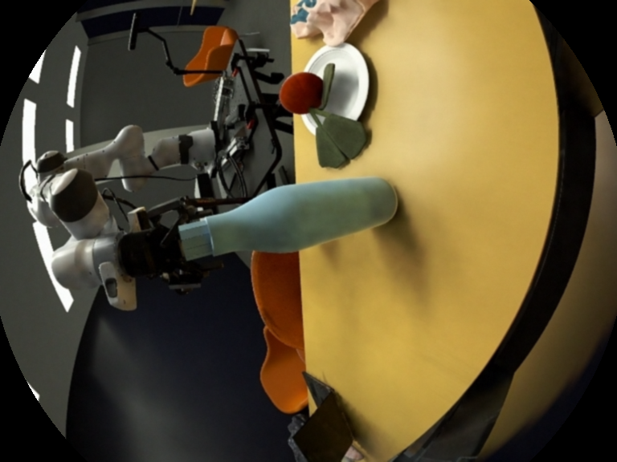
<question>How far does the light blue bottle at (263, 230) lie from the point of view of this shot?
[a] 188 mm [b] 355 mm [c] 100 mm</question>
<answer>[a]</answer>
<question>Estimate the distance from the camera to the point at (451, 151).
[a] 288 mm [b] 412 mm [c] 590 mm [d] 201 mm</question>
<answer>[d]</answer>
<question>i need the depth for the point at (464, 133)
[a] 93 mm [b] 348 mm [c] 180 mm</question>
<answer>[c]</answer>
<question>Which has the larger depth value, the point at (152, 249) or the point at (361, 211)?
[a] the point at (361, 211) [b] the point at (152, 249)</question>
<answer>[b]</answer>
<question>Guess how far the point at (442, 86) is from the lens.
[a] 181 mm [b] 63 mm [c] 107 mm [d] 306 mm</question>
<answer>[a]</answer>
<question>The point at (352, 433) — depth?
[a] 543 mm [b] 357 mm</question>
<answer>[a]</answer>
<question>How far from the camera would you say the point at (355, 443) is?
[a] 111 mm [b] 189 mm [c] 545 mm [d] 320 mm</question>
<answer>[c]</answer>
